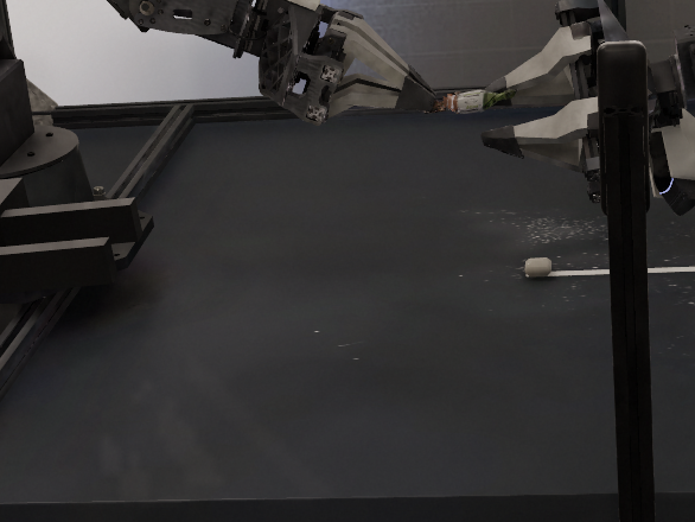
The estimated depth of the candy at x=486, y=97 from the camera is 1.2 meters.
The estimated depth of pixel x=208, y=246 from the camera is 1.4 meters.
The estimated depth of pixel x=218, y=145 from the camera is 1.7 meters.
The estimated depth of pixel x=109, y=440 from the camera is 1.1 meters.
The estimated depth of pixel x=676, y=452 from the camera is 1.0 meters.
